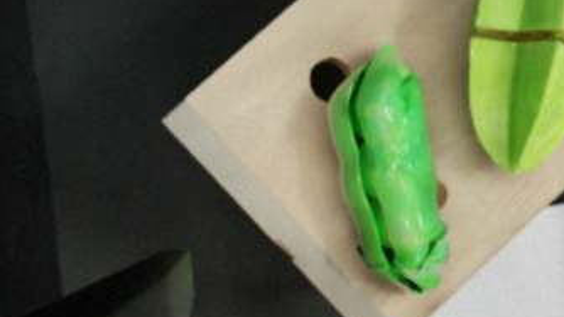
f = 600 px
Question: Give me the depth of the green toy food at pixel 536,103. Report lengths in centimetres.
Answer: About 19.4 centimeters

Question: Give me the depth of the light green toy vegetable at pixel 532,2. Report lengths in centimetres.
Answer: About 19.6 centimeters

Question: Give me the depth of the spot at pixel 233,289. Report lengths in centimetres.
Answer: About 35.3 centimeters

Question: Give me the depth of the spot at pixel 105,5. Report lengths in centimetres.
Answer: About 34.4 centimeters

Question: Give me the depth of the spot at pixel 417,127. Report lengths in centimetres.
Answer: About 19.8 centimeters

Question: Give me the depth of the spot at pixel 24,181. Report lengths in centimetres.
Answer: About 34.2 centimeters

